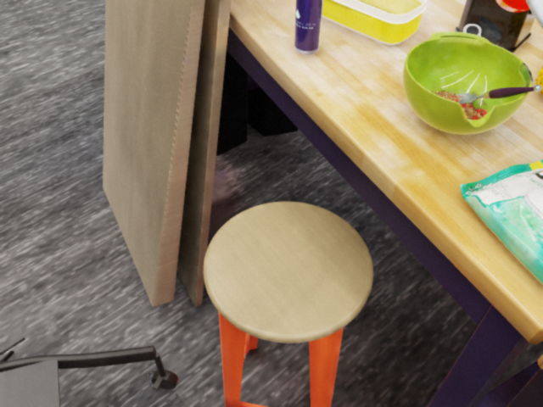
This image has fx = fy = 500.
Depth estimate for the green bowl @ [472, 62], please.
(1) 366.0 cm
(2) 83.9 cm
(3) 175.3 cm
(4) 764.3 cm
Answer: 2
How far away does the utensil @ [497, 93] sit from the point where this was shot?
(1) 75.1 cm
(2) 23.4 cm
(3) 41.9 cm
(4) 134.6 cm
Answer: 1
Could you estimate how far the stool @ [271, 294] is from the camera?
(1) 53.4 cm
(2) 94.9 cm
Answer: 2
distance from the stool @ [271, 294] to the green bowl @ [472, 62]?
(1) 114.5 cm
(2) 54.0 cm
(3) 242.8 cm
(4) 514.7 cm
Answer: 2
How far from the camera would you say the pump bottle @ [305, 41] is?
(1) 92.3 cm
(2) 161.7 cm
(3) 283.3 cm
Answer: 1
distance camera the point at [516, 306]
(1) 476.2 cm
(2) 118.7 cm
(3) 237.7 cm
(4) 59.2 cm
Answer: 4
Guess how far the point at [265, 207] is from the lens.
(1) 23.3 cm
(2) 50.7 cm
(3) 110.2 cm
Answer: 3
